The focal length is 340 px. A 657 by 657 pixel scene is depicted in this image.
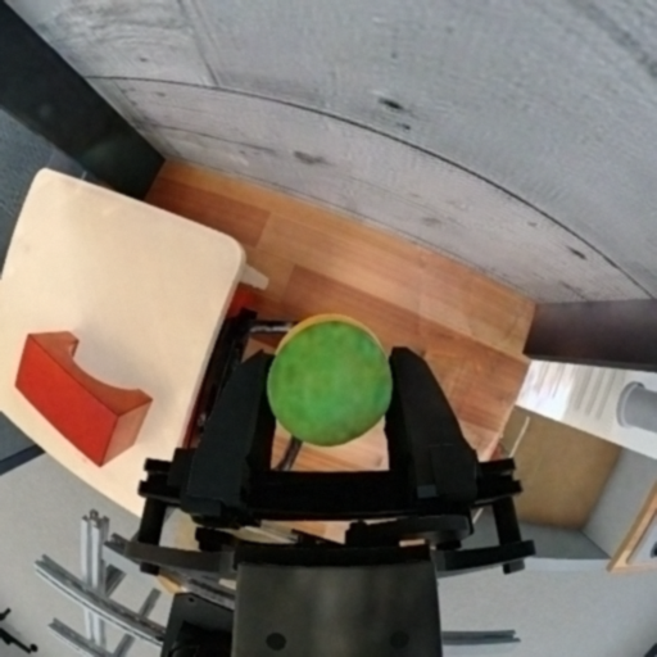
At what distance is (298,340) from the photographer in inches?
3.17

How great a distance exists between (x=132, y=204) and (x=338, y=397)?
0.437ft

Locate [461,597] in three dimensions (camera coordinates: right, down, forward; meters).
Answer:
(0.442, 0.895, 0.808)

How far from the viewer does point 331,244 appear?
9.25 inches

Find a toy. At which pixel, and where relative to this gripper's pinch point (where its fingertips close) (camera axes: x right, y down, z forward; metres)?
(324, 407), offset (-0.001, 0.005, -0.032)

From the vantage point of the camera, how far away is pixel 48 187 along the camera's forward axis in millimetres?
132

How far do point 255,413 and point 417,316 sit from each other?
7.04 inches

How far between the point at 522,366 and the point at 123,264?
0.918 feet

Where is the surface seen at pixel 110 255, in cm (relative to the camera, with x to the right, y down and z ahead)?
(-10.3, -3.4, 13.4)

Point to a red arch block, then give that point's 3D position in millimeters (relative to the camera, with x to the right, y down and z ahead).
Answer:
(82, 401), at (-97, 29, 106)

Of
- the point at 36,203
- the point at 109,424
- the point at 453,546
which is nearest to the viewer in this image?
the point at 453,546

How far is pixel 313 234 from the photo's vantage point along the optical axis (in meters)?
0.23

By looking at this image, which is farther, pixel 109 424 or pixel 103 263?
pixel 103 263

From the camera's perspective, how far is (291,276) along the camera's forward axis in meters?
0.24

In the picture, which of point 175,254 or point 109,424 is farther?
point 175,254

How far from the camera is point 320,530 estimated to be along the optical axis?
24.4cm

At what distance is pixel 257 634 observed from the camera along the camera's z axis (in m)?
0.03

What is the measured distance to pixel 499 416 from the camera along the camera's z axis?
241 millimetres

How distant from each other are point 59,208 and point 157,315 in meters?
0.09
